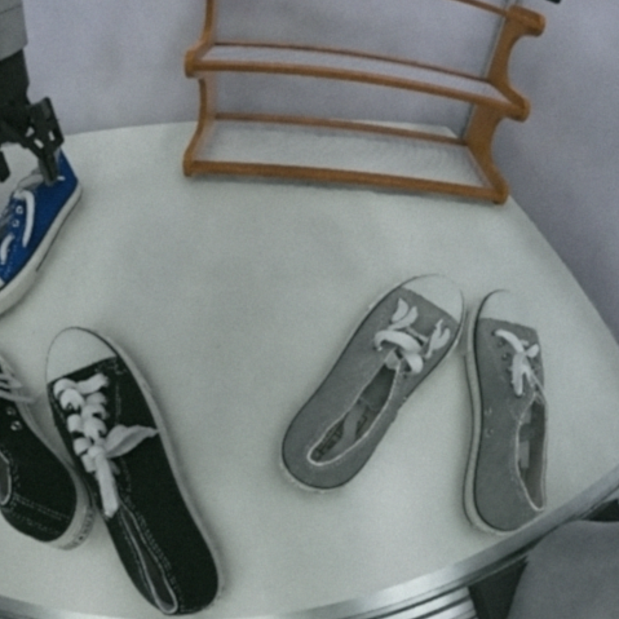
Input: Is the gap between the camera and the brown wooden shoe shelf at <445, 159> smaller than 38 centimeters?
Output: Nope
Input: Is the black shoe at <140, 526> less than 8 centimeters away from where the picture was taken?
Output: Nope
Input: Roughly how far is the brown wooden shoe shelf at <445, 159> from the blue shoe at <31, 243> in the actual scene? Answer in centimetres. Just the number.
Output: 62.3
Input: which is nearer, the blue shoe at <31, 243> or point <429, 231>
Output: blue shoe at <31, 243>
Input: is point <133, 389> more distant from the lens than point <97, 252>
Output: Nope
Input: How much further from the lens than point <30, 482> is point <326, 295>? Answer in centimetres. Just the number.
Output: 22.2
